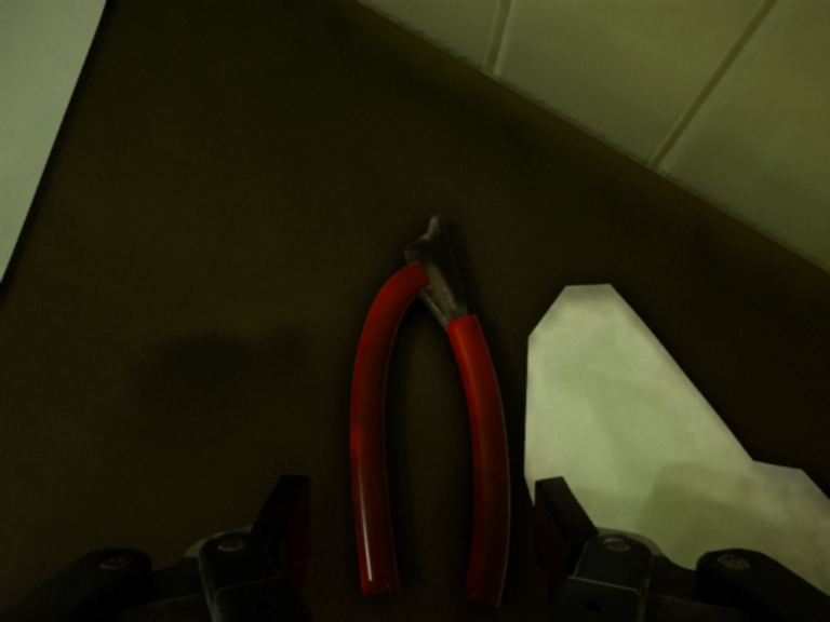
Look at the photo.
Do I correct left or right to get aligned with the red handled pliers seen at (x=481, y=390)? Right
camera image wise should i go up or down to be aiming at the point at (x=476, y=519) Down
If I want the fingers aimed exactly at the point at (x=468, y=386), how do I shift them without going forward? 1.5cm to the right, 2.1cm up
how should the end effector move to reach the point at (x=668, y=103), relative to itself 9.4cm to the right, 11.7cm up, 10.3cm forward
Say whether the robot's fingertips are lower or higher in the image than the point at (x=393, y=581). Higher
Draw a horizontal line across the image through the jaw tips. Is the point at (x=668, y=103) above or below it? Above
